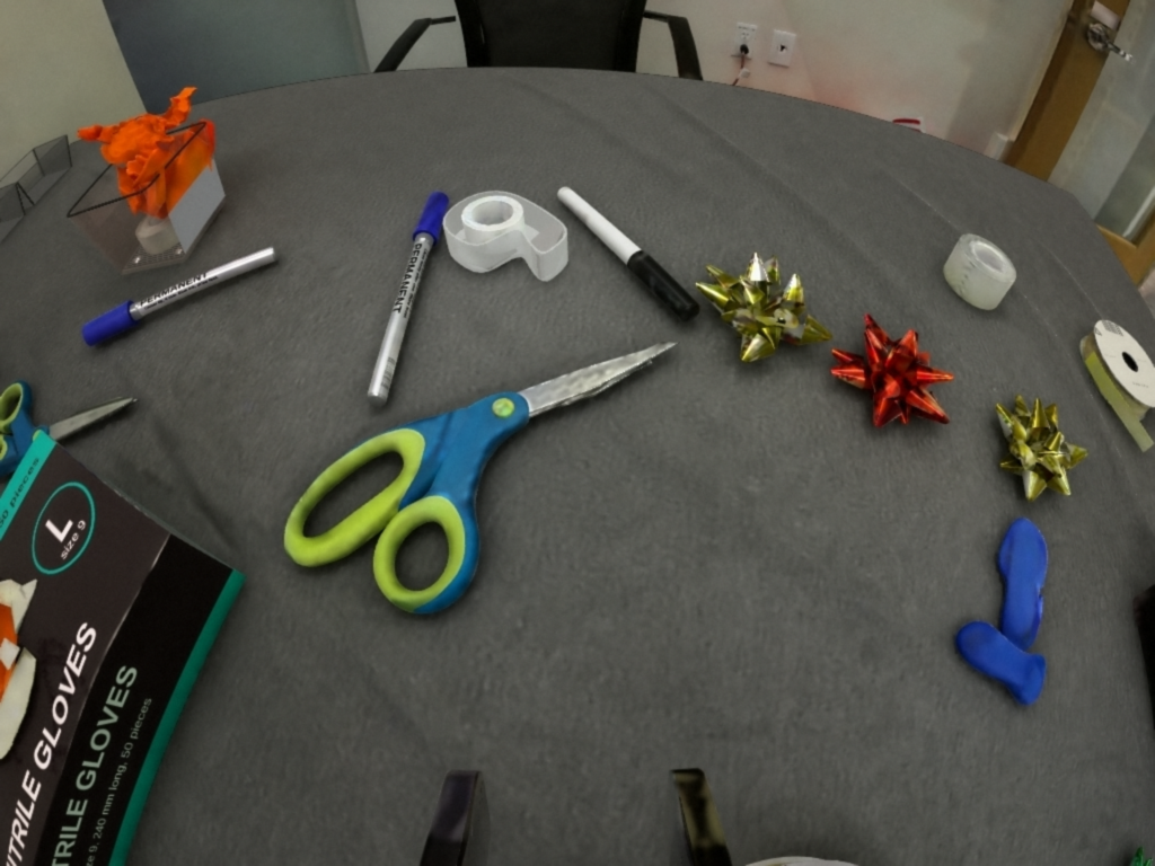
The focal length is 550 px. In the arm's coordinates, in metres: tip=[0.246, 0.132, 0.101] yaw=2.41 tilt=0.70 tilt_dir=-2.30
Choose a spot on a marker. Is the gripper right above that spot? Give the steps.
Marker: at (387, 356)
Going straight down, the gripper lands at: (576, 773)
Gap right in the picture ≈ -0.096 m
Gap up in the picture ≈ 0.184 m
Picture right, in the arm's axes = (cos(yaw), sin(yaw)) = (cos(2.41), sin(2.41)) = (-0.744, 0.668)
Picture up, in the arm's axes = (-sin(yaw), cos(yaw)) = (-0.668, -0.744)
Move = gap right × picture right + gap up × picture up = -0.096 × (-0.744, 0.668) + 0.184 × (-0.668, -0.744) = (-0.051, -0.201) m
Target = tip + move = (0.246, 0.132) + (-0.051, -0.201) = (0.195, -0.069) m
Length of the move = √((-0.051)² + (-0.201)²) = 0.207 m
Lined up (within 0.02 m)? 0.207 ≥ 0.02, so no
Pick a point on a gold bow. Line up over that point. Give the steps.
Gold bow: at (777, 312)
Going straight down, the gripper lands at: (576, 773)
Gap right in the picture ≈ 0.099 m
Gap up in the picture ≈ 0.201 m
Picture right, in the arm's axes = (cos(yaw), sin(yaw)) = (cos(2.41), sin(2.41)) = (-0.744, 0.668)
Picture up, in the arm's axes = (-sin(yaw), cos(yaw)) = (-0.668, -0.744)
Move = gap right × picture right + gap up × picture up = 0.099 × (-0.744, 0.668) + 0.201 × (-0.668, -0.744) = (-0.208, -0.083) m
Target = tip + move = (0.246, 0.132) + (-0.208, -0.083) = (0.038, 0.049) m
Length of the move = √((-0.208)² + (-0.083)²) = 0.224 m
Lined up to begin with (within 0.02 m)? 0.224 ≥ 0.02, so no
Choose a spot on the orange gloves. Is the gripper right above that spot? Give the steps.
Orange gloves: at (146, 165)
Going straight down, the gripper lands at: (576, 773)
Gap right in the picture ≈ -0.285 m
Gap up in the picture ≈ 0.295 m
Picture right, in the arm's axes = (cos(yaw), sin(yaw)) = (cos(2.41), sin(2.41)) = (-0.744, 0.668)
Picture up, in the arm's axes = (-sin(yaw), cos(yaw)) = (-0.668, -0.744)
Move = gap right × picture right + gap up × picture up = -0.285 × (-0.744, 0.668) + 0.295 × (-0.668, -0.744) = (0.015, -0.410) m
Target = tip + move = (0.246, 0.132) + (0.015, -0.410) = (0.261, -0.278) m
Length of the move = √(0.015² + (-0.410)²) = 0.410 m
Lined up (within 0.02 m)? 0.410 ≥ 0.02, so no
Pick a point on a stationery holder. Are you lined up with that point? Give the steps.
Stationery holder: at (177, 228)
Going straight down, the gripper lands at: (576, 773)
Gap right in the picture ≈ -0.295 m
Gap up in the picture ≈ 0.303 m
Picture right, in the arm's axes = (cos(yaw), sin(yaw)) = (cos(2.41), sin(2.41)) = (-0.744, 0.668)
Picture up, in the arm's axes = (-sin(yaw), cos(yaw)) = (-0.668, -0.744)
Move = gap right × picture right + gap up × picture up = -0.295 × (-0.744, 0.668) + 0.303 × (-0.668, -0.744) = (0.017, -0.422) m
Target = tip + move = (0.246, 0.132) + (0.017, -0.422) = (0.263, -0.290) m
Length of the move = √(0.017² + (-0.422)²) = 0.422 m
Lined up (within 0.02 m)? 0.422 ≥ 0.02, so no
